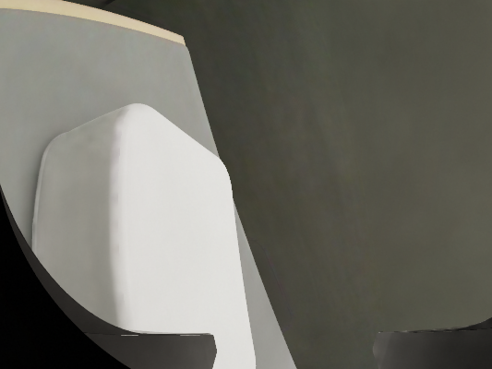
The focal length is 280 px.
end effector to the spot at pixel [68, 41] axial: 13.6 cm
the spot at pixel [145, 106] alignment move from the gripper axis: 10.9 cm to the left, then 11.1 cm up
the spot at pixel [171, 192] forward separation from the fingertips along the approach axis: 10.2 cm
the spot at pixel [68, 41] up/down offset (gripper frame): 20.0 cm up
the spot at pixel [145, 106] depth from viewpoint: 17.5 cm
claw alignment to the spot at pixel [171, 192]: 9.1 cm to the left, then 4.4 cm up
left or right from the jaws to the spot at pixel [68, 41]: Left
